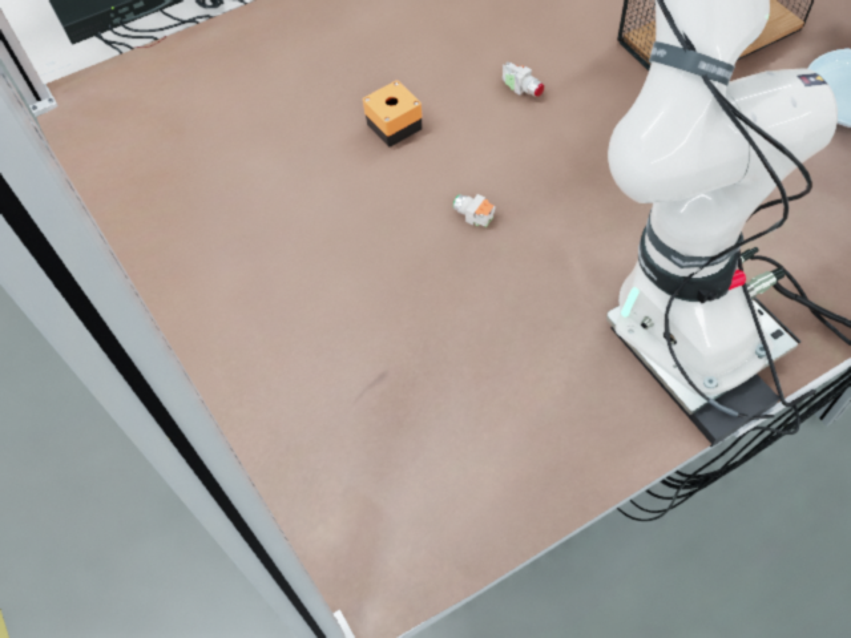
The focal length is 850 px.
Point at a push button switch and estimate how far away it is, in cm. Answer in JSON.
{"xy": [529, 85], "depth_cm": 147.4}
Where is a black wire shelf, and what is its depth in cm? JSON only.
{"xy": [644, 35], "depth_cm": 154.5}
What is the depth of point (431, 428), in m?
1.170
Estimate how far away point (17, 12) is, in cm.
171.4
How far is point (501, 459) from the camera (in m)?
1.141
